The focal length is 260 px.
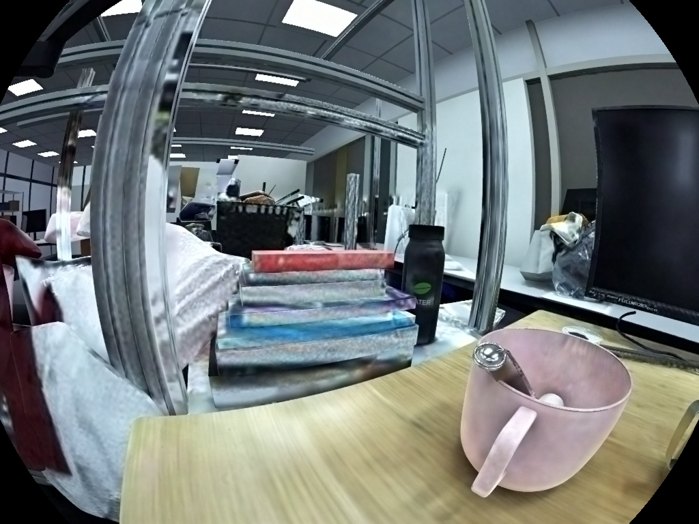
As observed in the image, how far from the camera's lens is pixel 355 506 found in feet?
0.377

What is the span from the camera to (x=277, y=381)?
288 mm

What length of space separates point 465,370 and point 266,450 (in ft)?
0.802

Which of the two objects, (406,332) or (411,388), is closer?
(411,388)

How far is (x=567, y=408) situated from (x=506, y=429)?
36 mm

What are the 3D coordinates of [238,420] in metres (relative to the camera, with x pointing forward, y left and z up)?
(0.186, 0.096, -0.138)

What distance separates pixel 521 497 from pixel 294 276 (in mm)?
342

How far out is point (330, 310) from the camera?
34.0 cm

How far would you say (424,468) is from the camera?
0.146 meters

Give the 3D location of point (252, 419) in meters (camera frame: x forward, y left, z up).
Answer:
(0.191, 0.084, -0.138)

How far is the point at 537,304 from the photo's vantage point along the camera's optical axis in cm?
79.9

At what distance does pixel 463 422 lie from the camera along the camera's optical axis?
0.153m

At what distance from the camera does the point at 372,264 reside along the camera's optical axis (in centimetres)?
40.2

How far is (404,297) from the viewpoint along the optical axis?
396 mm

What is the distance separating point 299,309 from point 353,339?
0.253ft

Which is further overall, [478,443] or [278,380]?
[278,380]

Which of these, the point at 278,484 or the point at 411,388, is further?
the point at 411,388
